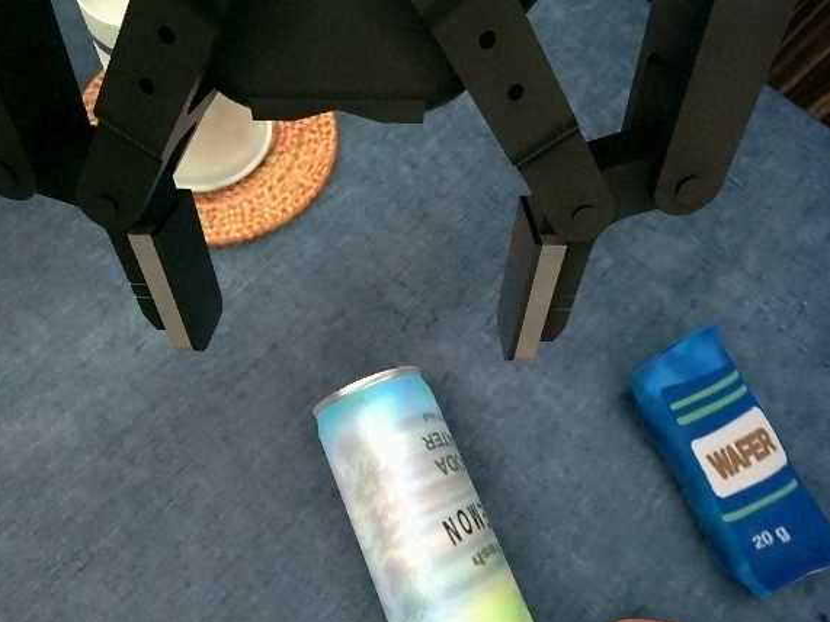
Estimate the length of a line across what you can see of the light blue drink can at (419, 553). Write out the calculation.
True span ≈ 5.4 cm
Edges: (370, 575), (489, 524)
Span in the image = √((489 − 370)² + (575 − 524)²) = 129 px
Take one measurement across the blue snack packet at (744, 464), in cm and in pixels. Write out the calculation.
True span ≈ 5.6 cm
Edges: (688, 501), (781, 440)
Span in the image = √((781 − 688)² + (501 − 440)²) = 111 px
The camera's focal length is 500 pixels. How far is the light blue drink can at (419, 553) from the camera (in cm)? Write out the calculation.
Distance from the camera = focal length × true span / span in the image = 500 × 5.4 / 129 = 20.9 cm
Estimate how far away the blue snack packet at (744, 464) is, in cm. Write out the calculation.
Distance from the camera = focal length × true span / span in the image = 500 × 5.6 / 111 = 25.2 cm
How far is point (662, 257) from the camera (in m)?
0.308
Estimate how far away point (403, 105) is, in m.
0.088
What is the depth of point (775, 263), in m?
0.314
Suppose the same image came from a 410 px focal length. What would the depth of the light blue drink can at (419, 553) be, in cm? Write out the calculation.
Distance from the camera = focal length × true span / span in the image = 410 × 5.4 / 129 = 17.2 cm
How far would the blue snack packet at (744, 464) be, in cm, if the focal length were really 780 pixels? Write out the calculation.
Distance from the camera = focal length × true span / span in the image = 780 × 5.6 / 111 = 39.4 cm
